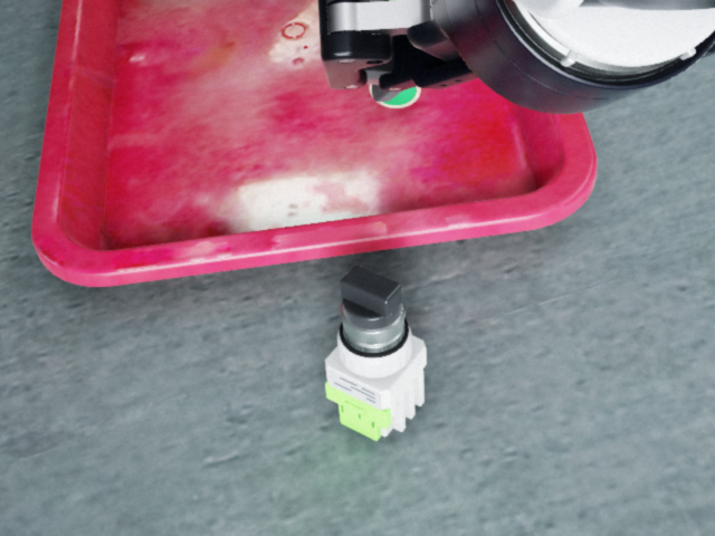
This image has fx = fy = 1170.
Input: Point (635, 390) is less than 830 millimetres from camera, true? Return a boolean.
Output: True
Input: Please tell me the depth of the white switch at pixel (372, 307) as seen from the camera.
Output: About 423 millimetres
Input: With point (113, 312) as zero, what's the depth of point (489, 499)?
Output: About -82 millimetres
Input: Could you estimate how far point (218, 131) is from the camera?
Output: About 593 millimetres
